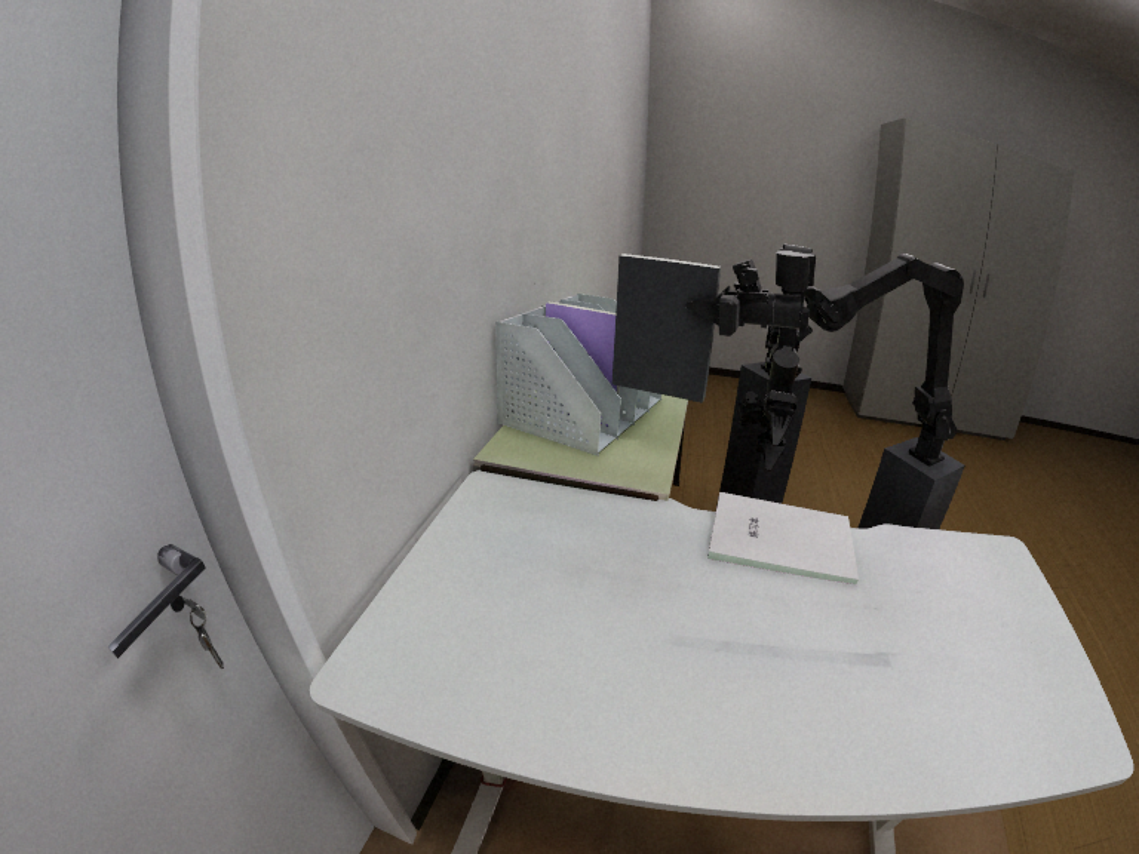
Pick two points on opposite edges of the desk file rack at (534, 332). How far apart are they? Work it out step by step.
Physical size ~ 33.0 cm
Edge pixels: (495, 344), (618, 438)
Size in the image = sqrt((618 - 495)**2 + (438 - 344)**2) = 155 px
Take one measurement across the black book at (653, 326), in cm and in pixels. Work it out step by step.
Physical size ~ 18.5 cm
Edge pixels: (615, 322), (713, 334)
Size in the image = sqrt((713 - 615)**2 + (334 - 322)**2) = 99 px
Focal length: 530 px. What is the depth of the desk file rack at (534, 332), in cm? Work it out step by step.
Distance = focal length * physical size / size in the image = 530 * 33.0 / 155 = 112.8 cm
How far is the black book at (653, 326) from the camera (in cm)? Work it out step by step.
Distance = focal length * physical size / size in the image = 530 * 18.5 / 99 = 99.0 cm
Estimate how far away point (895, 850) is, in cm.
80.0
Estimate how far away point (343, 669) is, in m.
0.600
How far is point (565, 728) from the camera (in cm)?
54.7
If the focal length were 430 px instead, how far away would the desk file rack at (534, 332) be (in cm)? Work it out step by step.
Distance = focal length * physical size / size in the image = 430 * 33.0 / 155 = 91.5 cm
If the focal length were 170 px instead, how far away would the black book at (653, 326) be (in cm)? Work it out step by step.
Distance = focal length * physical size / size in the image = 170 * 18.5 / 99 = 31.8 cm
